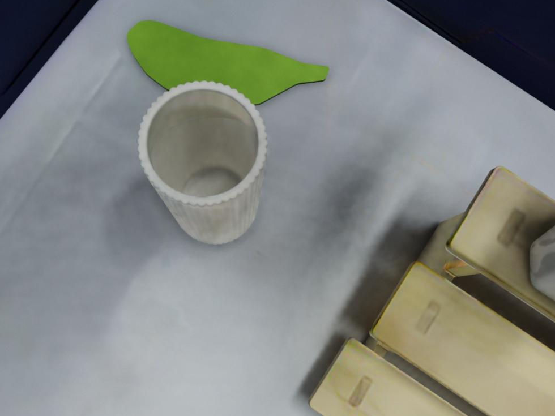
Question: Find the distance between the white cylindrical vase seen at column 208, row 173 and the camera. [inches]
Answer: Maybe 20.7 inches.

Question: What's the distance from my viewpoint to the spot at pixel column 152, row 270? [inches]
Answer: Its depth is about 20.2 inches.

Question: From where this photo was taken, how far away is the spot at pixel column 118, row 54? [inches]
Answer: Around 21.5 inches.

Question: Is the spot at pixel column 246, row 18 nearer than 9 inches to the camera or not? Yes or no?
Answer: No.

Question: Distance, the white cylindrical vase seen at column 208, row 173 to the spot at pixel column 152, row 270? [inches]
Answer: 4.0 inches

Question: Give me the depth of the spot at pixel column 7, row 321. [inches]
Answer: Somewhere near 19.6 inches.

